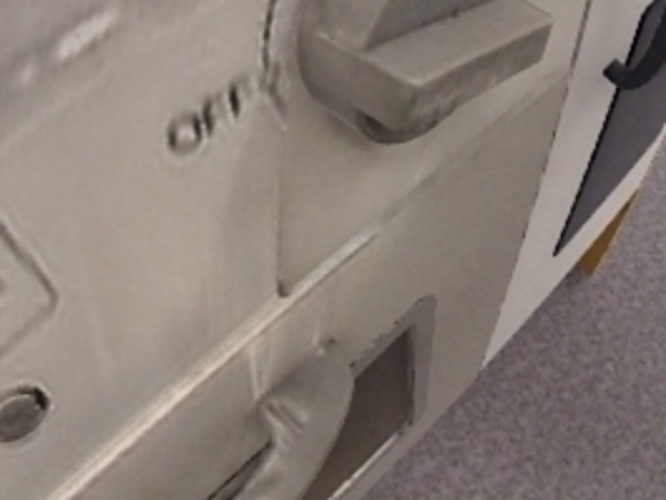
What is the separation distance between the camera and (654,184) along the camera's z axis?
74.7 cm

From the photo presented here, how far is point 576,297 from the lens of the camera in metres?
0.67

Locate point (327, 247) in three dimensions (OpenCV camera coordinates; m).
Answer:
(-0.001, -0.001, 0.134)

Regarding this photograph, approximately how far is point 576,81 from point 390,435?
9.08 inches

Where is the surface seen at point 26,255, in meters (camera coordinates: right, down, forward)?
(-0.043, 0.001, 0.072)

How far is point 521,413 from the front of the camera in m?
0.61

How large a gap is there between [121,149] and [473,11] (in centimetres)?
5.9

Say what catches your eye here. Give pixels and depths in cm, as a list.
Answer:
- oven knob (403,51): 7.7 cm

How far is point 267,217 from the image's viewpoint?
0.359 ft

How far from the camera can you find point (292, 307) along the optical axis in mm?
132

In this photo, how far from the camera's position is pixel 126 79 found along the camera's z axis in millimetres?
68

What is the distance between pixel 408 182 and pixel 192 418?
78 mm

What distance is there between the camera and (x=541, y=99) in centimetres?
16.3

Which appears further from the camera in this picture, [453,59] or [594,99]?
[594,99]

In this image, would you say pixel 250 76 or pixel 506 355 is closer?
pixel 250 76

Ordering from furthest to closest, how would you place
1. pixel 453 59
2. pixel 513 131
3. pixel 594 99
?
pixel 594 99 > pixel 513 131 > pixel 453 59

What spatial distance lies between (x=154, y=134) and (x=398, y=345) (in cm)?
16.3

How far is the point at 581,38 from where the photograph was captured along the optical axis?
0.17m
